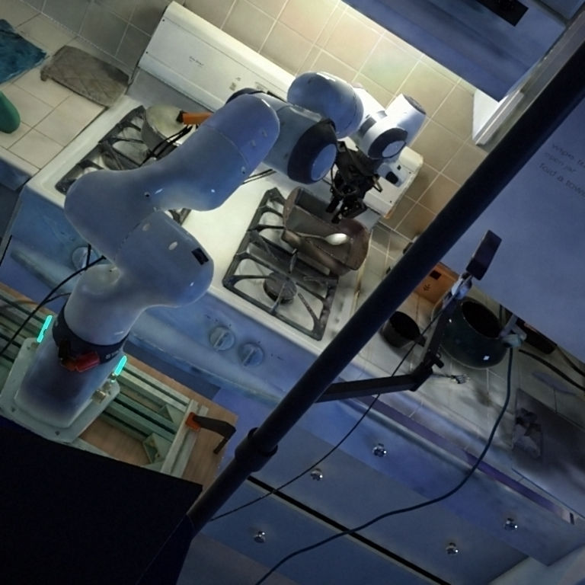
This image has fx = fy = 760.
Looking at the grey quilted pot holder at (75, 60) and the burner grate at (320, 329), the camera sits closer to the burner grate.
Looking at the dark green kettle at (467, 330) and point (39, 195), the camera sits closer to point (39, 195).
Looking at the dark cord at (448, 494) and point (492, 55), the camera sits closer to point (492, 55).
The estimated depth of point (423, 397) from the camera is 1.73 m.
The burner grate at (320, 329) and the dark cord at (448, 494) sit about 0.49 m from each other.
